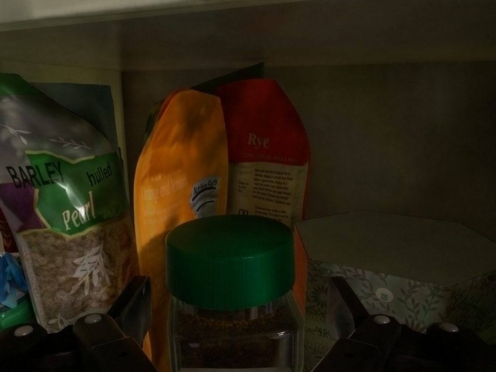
Tell me the sideways distance I'd have to cover to line up with the spot at pixel (58, 128). Reply in plain English.
That's 13.0 cm to the left.

Tell me the sideways distance I'd have to cover to line up with the spot at pixel (66, 187). Reply in plain English.
That's 12.0 cm to the left.

Tell me the sideways distance I'd have to cover to line up with the spot at pixel (394, 195). Reply in plain English.
That's 16.9 cm to the right.

Ignoring left-right and up-down, how far ahead of the fingers along the approach axis is the spot at pixel (58, 128)? Reply in plain English.
10.7 cm along the approach axis.

How far must I push the gripper forward so the fingertips line up with the spot at pixel (66, 187)? Reply in plain English.
9.1 cm along the approach axis.

Looking at the wrist camera feed, what's the up/down separation between the spot at pixel (58, 128) and the gripper's pointing line? Reply in plain English.
7.1 cm up relative to the gripper axis.

Tell me whether the spot at pixel (66, 187) is above or below the gripper axis in the wrist view, and how far. Reply in plain English.
Shift 3.1 cm up to line up.

